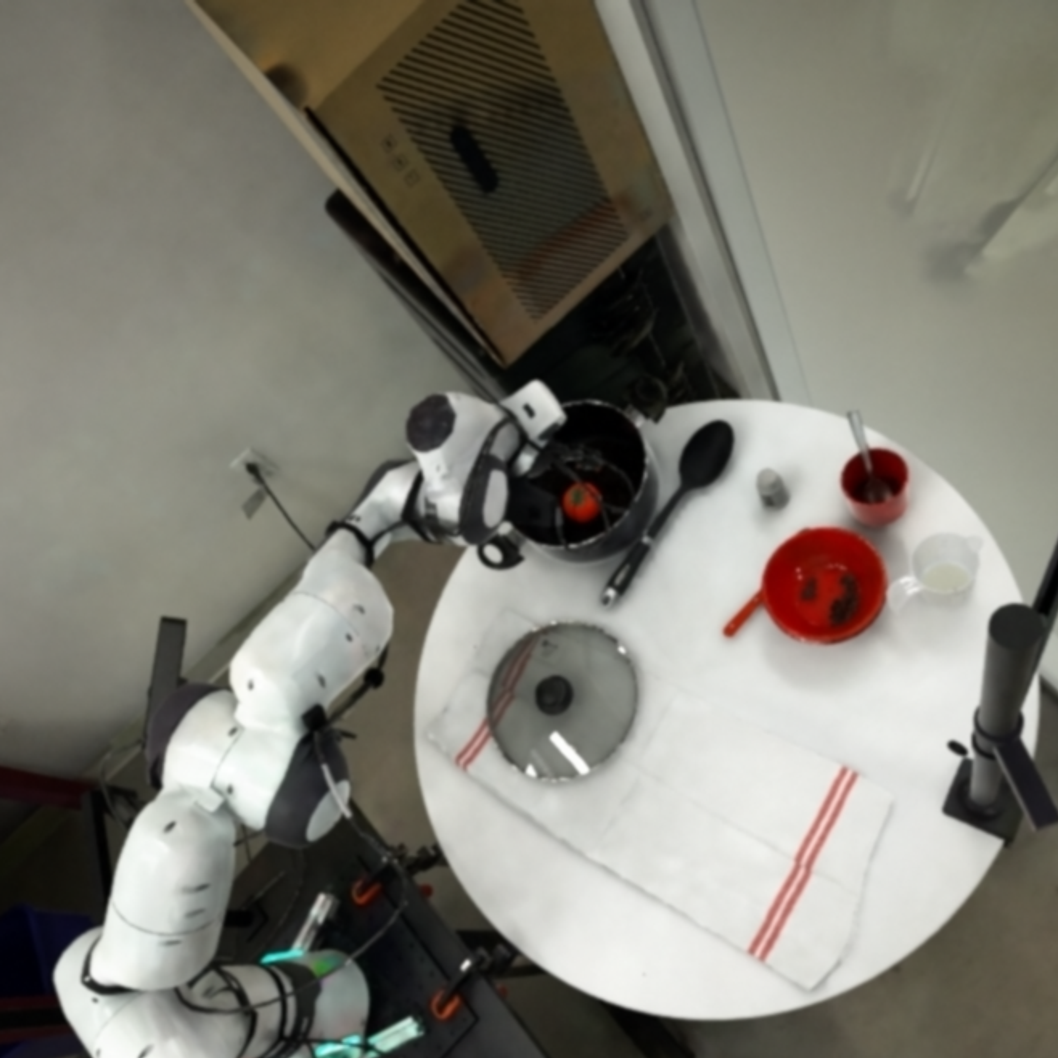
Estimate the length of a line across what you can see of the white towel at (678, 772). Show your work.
True span ~ 27.0 cm
Edges: (617, 874), (717, 709)
Span in pixels = sqrt((717 - 617)**2 + (874 - 709)**2) = 193 px
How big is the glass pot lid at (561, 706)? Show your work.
True span ~ 24.7 cm
Edges: (561, 620), (561, 781)
Span in pixels = 781 - 620 = 161 px
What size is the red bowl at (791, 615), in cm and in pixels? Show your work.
True span ~ 16.3 cm
Edges: (760, 584), (887, 584)
Span in pixels = 887 - 760 = 127 px
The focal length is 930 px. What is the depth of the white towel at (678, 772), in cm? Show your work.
Depth = focal length * true span / span in pixels = 930 * 27.0 / 193 = 130.1 cm
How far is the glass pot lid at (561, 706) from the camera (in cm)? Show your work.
Depth = focal length * true span / span in pixels = 930 * 24.7 / 161 = 142.7 cm
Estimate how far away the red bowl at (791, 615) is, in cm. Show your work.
Depth = focal length * true span / span in pixels = 930 * 16.3 / 127 = 119.4 cm
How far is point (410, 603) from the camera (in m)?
2.489
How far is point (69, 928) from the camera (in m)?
2.261
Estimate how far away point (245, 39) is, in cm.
105.9
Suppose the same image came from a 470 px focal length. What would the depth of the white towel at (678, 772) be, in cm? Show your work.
Depth = focal length * true span / span in pixels = 470 * 27.0 / 193 = 65.8 cm
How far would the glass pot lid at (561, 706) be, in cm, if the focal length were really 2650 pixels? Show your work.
Depth = focal length * true span / span in pixels = 2650 * 24.7 / 161 = 406.6 cm
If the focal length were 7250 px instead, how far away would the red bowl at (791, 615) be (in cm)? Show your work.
Depth = focal length * true span / span in pixels = 7250 * 16.3 / 127 = 930.5 cm
